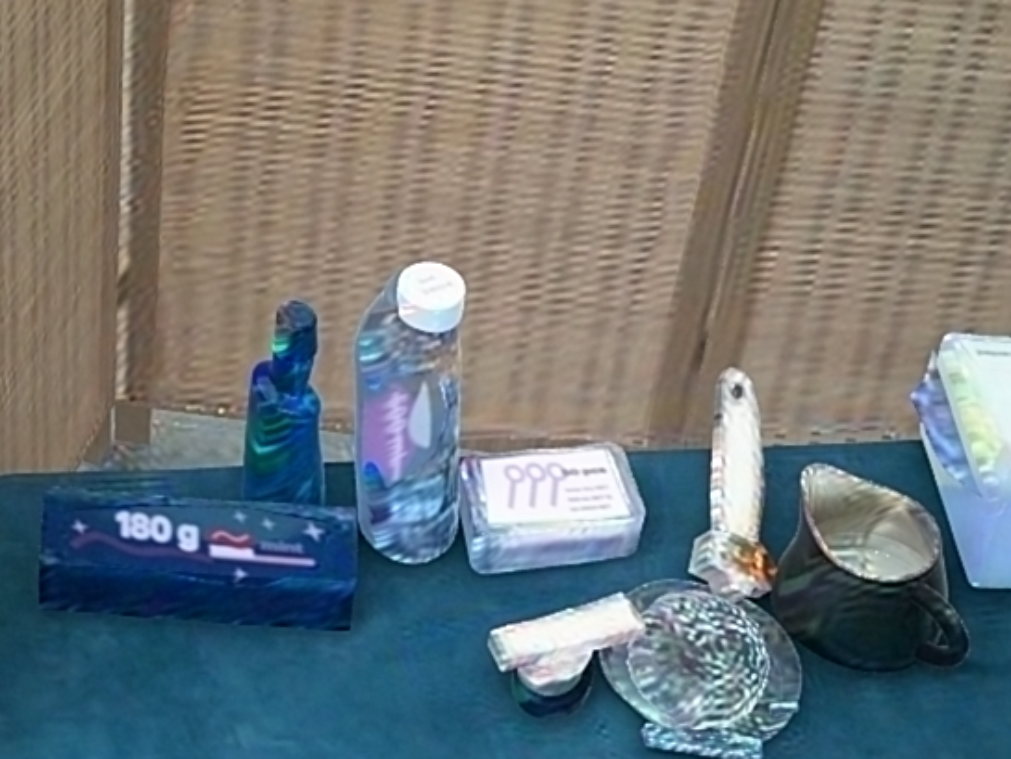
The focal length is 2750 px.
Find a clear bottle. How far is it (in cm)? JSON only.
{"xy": [401, 388], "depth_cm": 135.0}
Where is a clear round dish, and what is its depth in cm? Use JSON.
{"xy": [689, 676], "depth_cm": 135.8}
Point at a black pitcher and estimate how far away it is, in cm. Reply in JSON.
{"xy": [854, 594], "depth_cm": 138.1}
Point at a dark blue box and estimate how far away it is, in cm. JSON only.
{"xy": [78, 572], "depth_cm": 137.3}
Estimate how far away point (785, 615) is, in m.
1.415
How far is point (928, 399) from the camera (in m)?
1.476
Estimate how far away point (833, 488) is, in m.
1.426
